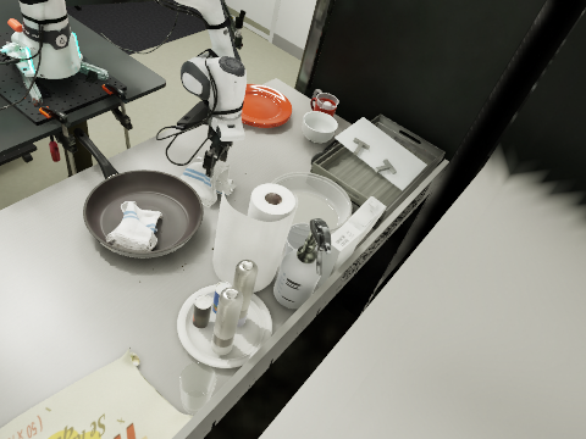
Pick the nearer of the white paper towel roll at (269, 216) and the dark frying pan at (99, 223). the white paper towel roll
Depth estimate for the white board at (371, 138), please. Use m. 1.72 m
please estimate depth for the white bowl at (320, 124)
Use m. 1.80 m
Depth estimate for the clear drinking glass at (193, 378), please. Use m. 1.02 m
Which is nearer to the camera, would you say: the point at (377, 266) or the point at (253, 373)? the point at (253, 373)
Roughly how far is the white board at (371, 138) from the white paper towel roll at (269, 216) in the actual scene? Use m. 0.78 m
